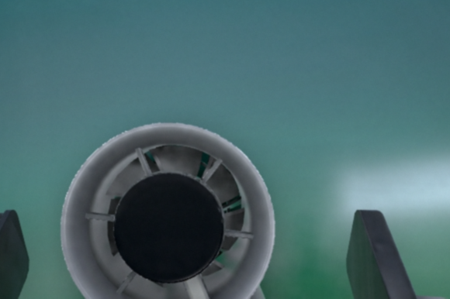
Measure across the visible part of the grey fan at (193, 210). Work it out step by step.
Physical size ~ 5.7 cm
Endpoints: (62, 210), (272, 210)
Size in pixels = 272 - 62 = 210 px
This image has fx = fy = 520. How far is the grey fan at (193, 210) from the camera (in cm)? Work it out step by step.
Distance = focal length * physical size / size in pixels = 520 * 5.7 / 210 = 14.1 cm
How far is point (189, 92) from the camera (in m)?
0.205
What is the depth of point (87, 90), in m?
0.207
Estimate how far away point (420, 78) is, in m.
0.201
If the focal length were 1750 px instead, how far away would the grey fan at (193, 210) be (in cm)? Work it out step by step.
Distance = focal length * physical size / size in pixels = 1750 * 5.7 / 210 = 47.5 cm
